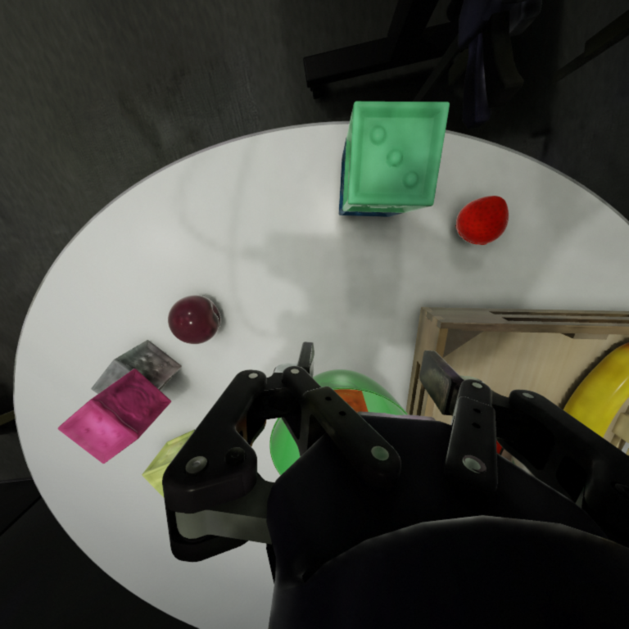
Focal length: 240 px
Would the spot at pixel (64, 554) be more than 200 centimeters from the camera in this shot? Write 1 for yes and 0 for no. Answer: 0
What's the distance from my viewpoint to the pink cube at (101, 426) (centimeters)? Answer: 22.4 centimeters.
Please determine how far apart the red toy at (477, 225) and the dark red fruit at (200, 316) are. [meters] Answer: 0.278 meters.
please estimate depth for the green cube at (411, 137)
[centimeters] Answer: 14.4 centimeters.
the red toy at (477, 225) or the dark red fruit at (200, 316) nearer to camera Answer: The red toy.
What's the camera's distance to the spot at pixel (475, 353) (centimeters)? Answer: 29.3 centimeters.
